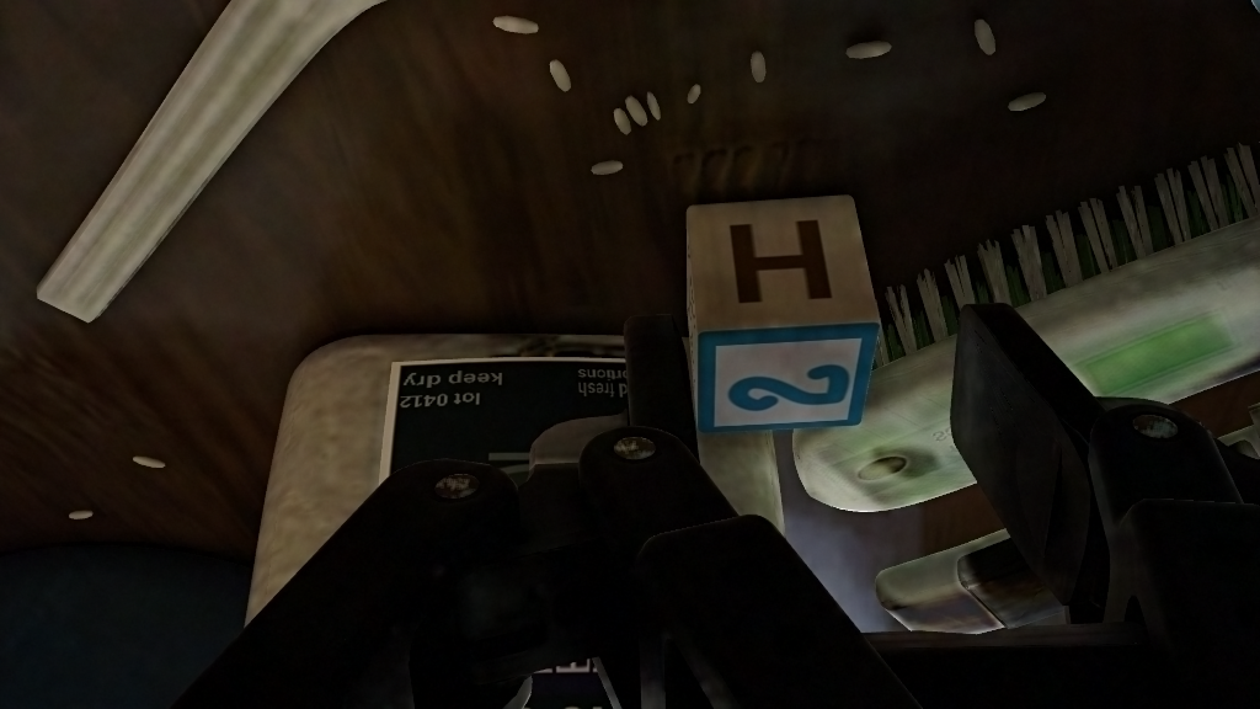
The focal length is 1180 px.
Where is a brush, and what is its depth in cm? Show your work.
Location: (1184, 297)
Edges: (1120, 221), (1186, 397)
Apparent span = √((1186 - 1120)² + (397 - 221)²) = 188 px
Actual span ≈ 3.4 cm
Depth = focal length · actual span / apparent span = 1180 · 3.4 / 188 = 21.3 cm
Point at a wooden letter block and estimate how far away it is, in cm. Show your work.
Location: (791, 297)
Edges: (775, 199), (790, 429)
Apparent span = √((790 - 775)² + (429 - 199)²) = 230 px
Actual span ≈ 4.1 cm
Depth = focal length · actual span / apparent span = 1180 · 4.1 / 230 = 21.0 cm
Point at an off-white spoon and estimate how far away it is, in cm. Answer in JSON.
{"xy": [163, 175], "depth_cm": 19.7}
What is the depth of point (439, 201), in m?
0.210
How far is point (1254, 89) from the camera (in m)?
0.196
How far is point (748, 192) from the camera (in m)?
0.211
